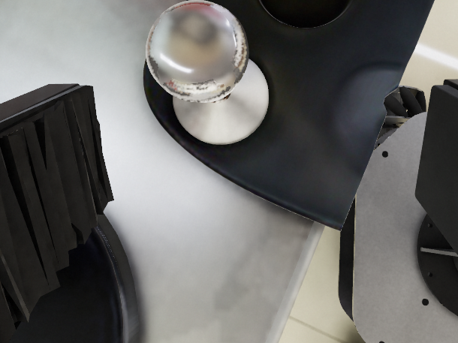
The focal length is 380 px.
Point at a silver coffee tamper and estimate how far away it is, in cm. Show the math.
Location: (195, 58)
Edge pixels: (168, 92), (249, 51)
Size in pixels = √((249 − 168)² + (92 − 51)²) = 91 px
Actual size ≈ 3.7 cm
Distance from the camera = focal length × actual size ÷ size in pixels = 380 × 3.7 ÷ 91 = 15.5 cm
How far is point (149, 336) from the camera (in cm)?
21.8
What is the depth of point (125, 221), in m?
0.228
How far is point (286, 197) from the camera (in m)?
0.218
